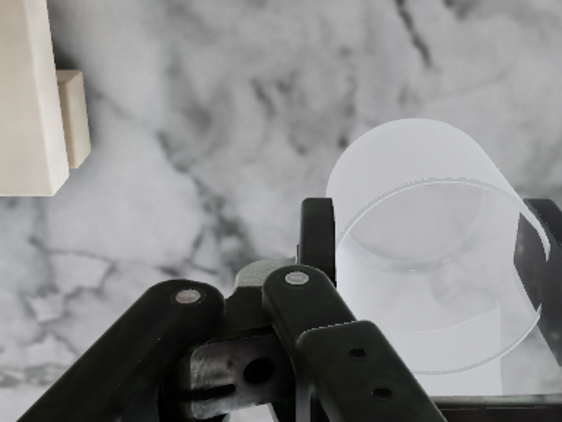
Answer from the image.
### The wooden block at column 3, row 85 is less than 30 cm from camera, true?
yes

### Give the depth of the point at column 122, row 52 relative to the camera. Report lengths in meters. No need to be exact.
0.21

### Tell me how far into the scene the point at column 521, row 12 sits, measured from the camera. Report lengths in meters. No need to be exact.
0.20

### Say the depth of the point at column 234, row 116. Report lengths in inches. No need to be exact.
9

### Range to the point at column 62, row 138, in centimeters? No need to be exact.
20

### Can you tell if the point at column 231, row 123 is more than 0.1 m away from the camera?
yes

